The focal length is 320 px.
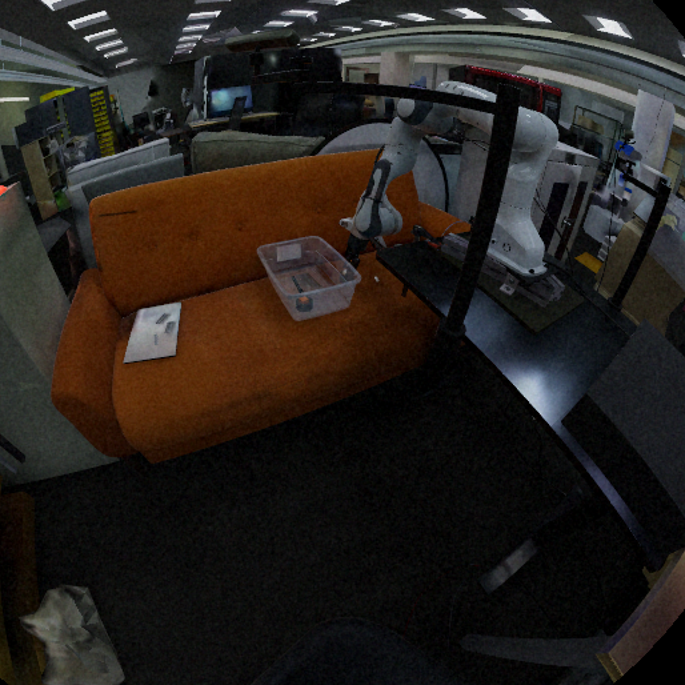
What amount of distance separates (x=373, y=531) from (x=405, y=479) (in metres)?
0.239

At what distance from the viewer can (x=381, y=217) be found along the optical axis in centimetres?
95.9

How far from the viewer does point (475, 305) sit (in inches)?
28.05

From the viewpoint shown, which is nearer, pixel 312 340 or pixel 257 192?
pixel 312 340

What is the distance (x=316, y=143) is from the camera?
1382 millimetres

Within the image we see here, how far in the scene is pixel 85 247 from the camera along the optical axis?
4.272ft

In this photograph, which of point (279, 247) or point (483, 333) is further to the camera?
point (279, 247)

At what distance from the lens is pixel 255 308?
3.712ft

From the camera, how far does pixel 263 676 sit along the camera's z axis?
324mm

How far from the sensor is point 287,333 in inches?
40.90

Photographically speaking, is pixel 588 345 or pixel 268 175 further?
pixel 268 175

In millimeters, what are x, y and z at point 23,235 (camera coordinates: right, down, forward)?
(-1023, -334, 635)

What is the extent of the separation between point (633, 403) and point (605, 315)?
416 mm

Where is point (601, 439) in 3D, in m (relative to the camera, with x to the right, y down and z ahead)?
(0.438, 0.166, 0.409)

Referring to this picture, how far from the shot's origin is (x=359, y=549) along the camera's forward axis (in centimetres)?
95.5

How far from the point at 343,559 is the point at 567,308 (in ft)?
3.332

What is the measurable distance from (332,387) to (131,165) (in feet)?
4.800
